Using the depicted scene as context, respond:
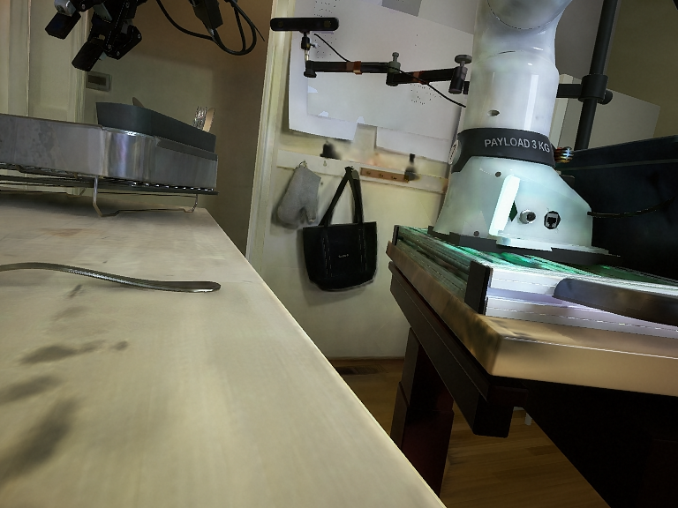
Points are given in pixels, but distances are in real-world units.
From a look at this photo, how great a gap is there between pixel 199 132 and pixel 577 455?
73.1 centimetres

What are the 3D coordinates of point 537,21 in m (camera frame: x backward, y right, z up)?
(-0.528, 0.249, 0.292)

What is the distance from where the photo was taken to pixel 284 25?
107.1 cm

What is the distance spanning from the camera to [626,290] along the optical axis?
0.283m

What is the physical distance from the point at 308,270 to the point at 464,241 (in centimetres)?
191.9

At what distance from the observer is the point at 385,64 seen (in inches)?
40.10

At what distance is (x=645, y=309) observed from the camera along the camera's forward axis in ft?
0.888

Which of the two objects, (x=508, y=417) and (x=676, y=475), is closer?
(x=508, y=417)

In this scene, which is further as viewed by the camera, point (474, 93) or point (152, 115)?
point (152, 115)

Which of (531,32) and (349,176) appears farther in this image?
(349,176)

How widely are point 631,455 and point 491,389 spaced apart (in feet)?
0.665

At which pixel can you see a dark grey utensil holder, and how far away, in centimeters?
[182, 137], 68.4 centimeters

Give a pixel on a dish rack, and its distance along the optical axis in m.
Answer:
[36, 149], 0.562 m

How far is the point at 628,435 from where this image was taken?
0.403 m

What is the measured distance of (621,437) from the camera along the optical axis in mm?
410

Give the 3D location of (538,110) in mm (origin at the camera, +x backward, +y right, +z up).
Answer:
(-515, 245, 176)

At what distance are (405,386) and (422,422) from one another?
0.055 meters

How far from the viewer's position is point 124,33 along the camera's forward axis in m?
0.566

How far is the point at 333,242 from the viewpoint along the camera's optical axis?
92.97 inches
